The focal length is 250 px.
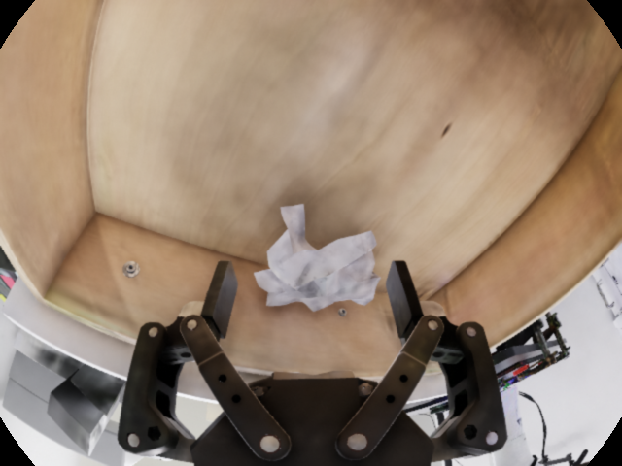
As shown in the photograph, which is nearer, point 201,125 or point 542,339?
point 201,125

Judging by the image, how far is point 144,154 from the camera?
4.84 inches

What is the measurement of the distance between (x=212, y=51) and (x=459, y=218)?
196 mm

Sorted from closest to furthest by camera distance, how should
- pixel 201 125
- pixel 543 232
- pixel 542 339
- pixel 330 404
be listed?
pixel 330 404 < pixel 201 125 < pixel 543 232 < pixel 542 339

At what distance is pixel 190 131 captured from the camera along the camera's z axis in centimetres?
11.7

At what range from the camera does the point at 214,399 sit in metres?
0.12

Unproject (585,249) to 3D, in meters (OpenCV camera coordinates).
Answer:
(0.205, 0.012, 0.103)

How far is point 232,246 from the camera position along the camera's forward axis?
0.18 metres

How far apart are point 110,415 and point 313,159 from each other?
112.9 cm

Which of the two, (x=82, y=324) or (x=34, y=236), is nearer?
(x=34, y=236)

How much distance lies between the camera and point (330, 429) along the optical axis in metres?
0.06

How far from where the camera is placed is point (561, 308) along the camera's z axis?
79.1 centimetres

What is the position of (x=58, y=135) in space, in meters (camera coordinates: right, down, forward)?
(-0.137, -0.053, 0.077)

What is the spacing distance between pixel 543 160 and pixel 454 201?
3.64 inches

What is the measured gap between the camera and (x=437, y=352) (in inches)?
3.61

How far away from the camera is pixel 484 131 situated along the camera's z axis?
0.393ft

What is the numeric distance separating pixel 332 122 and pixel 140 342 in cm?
13.8
